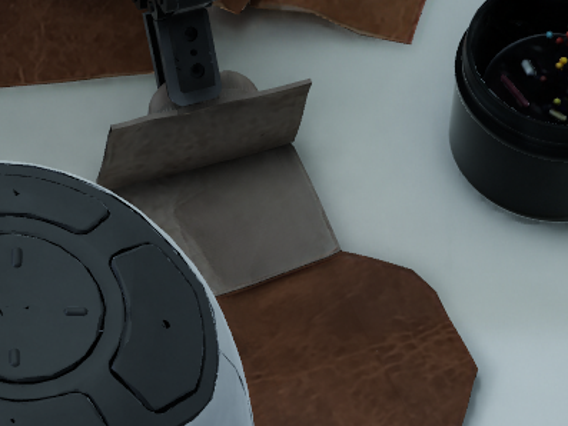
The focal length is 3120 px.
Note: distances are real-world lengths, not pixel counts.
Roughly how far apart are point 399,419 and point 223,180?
5.51 inches

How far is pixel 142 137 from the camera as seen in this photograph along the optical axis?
1.320 m

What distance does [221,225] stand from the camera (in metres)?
1.344

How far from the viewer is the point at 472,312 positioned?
4.359 ft

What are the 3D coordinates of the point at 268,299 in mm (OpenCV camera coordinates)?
(-7, 37, 1326)

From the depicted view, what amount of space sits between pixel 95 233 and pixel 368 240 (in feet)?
2.576

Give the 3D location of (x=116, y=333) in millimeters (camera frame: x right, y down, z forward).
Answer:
(-30, 21, 555)

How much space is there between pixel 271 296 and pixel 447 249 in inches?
3.19

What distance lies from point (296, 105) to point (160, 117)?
6.6 centimetres

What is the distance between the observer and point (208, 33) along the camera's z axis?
1300mm

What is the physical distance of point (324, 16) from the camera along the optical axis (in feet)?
4.632

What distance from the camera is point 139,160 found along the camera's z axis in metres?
1.333

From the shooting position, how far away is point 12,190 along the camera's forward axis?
1.866 feet

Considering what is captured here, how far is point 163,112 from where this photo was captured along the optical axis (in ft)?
4.287

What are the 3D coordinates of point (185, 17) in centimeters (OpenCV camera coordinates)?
(-4.1, -8.0, 128.7)

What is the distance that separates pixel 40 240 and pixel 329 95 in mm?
836

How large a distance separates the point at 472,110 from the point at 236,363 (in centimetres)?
75.7

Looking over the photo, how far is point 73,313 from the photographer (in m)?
0.556
